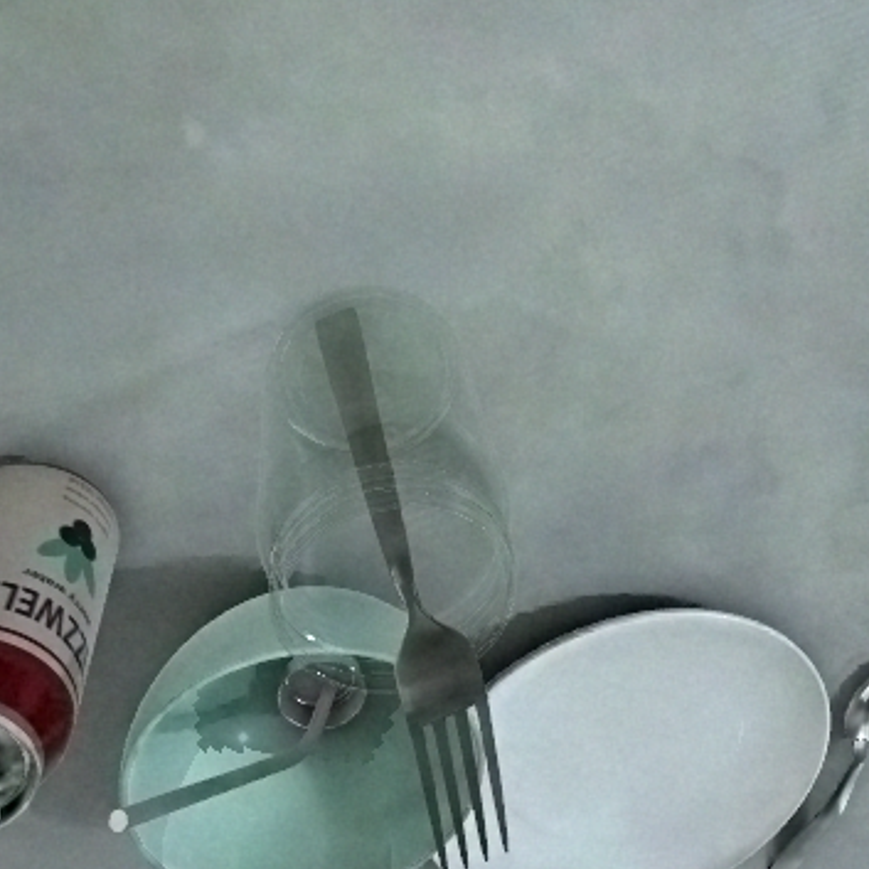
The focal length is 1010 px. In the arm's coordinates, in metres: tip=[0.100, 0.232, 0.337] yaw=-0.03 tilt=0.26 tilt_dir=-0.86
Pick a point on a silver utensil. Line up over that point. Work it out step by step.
Silver utensil: at (304, 707)
Spot straight below the gripper: (337, 74)
Error right in the image: about -0.034 m
Error up in the image: about -0.276 m
Image right, in the arm's axes = (cos(yaw), sin(yaw)) = (cos(-0.03), sin(-0.03)) = (1.000, -0.030)
Image up, in the arm's axes = (-sin(yaw), cos(yaw)) = (0.030, 1.000)
Move = error right * image right + error up * image up = -0.034 * (1.000, -0.030) + (-0.276) * (0.030, 1.000) = (-0.042, -0.275) m
Goal = tip + move = (0.100, 0.232) + (-0.042, -0.275) = (0.058, -0.043) m
Length of the move = sqrt((-0.042)^2 + (-0.275)^2) = 0.278 m
Lined up before the move (within 0.02 m)? 0.278 >= 0.02, so no
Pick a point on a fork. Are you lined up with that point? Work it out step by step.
Fork: at (439, 675)
Spot straight below the gripper: (337, 74)
Error right in the image: about 0.013 m
Error up in the image: about -0.140 m
Image right, in the arm's axes = (cos(yaw), sin(yaw)) = (cos(-0.03), sin(-0.03)) = (1.000, -0.030)
Image up, in the arm's axes = (-sin(yaw), cos(yaw)) = (0.030, 1.000)
Move = error right * image right + error up * image up = 0.013 * (1.000, -0.030) + (-0.140) * (0.030, 1.000) = (0.009, -0.140) m
Goal = tip + move = (0.100, 0.232) + (0.009, -0.140) = (0.109, 0.092) m
Length of the move = sqrt(0.009^2 + (-0.140)^2) = 0.140 m
Lined up (within 0.02 m)? 0.140 >= 0.02, so no
